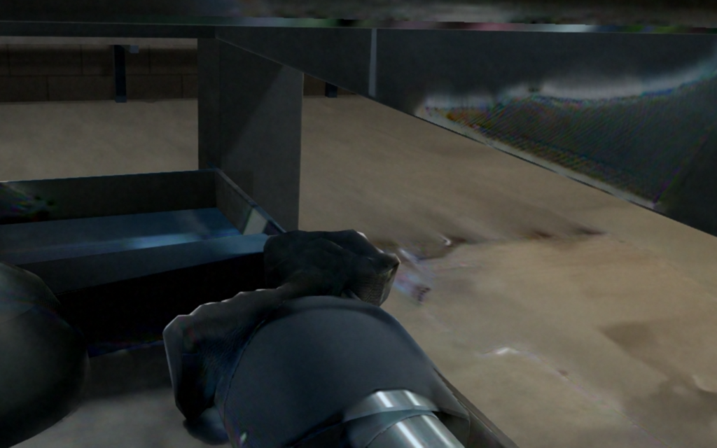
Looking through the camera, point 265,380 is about 0.455 m away.
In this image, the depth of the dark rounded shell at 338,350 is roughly 0.467 m.
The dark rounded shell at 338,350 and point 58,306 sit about 0.190 m from each other.
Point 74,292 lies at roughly 0.535 m from the camera.
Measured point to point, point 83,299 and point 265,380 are 0.163 m apart.
